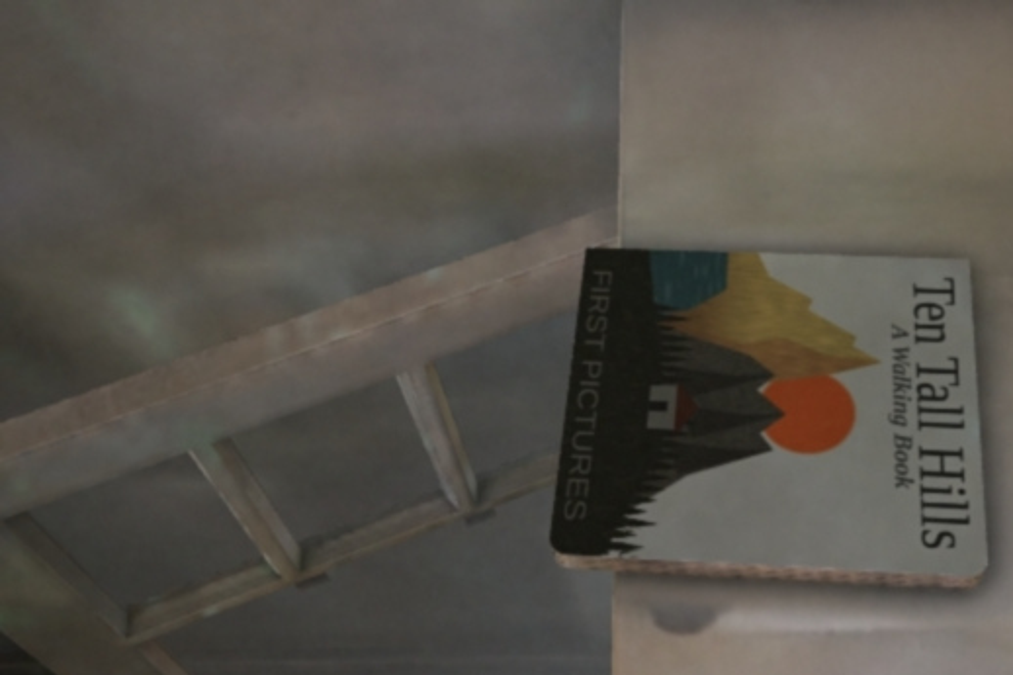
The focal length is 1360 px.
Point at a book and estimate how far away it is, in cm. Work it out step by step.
Location: (765, 450)
Opposite edges: (565, 412), (979, 425)
Apparent size = sqrt((979 - 565)^2 + (425 - 412)^2) = 414 px
Real size: about 18.0 cm
Distance = focal length * real size / apparent size = 1360 * 18.0 / 414 = 59.1 cm
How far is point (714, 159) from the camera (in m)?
0.699
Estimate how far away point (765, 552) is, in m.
0.564
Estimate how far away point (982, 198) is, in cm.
67.5
